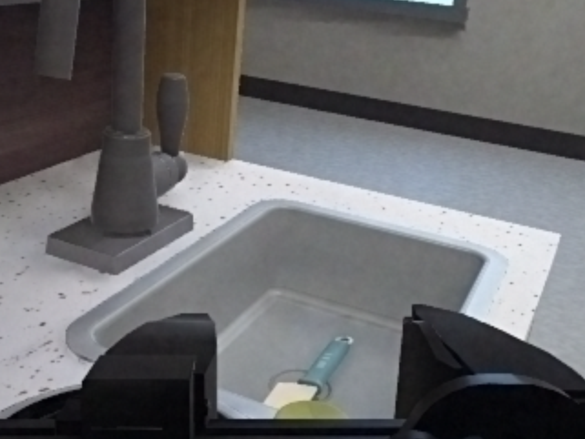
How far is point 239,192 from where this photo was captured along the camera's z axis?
59.7 centimetres

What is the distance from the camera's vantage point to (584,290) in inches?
77.89

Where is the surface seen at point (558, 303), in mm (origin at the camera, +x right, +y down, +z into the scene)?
(646, 206, 1891)

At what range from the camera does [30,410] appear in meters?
0.284

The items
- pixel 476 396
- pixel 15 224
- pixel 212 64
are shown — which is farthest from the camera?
pixel 212 64

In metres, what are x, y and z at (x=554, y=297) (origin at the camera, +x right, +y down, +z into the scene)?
(0.646, 0.195, 1.918)

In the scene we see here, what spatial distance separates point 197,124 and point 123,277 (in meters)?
0.259

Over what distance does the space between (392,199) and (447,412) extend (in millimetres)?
532

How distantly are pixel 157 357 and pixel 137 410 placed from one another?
0.039 feet

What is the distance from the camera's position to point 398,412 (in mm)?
146

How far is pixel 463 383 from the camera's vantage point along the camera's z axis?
0.093 m

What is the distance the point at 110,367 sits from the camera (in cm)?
10.3

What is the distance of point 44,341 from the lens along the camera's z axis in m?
0.365

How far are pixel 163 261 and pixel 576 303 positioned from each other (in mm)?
1643

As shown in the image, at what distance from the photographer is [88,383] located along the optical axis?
9.7cm

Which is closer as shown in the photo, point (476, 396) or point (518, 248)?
point (476, 396)

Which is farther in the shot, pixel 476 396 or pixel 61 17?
pixel 61 17
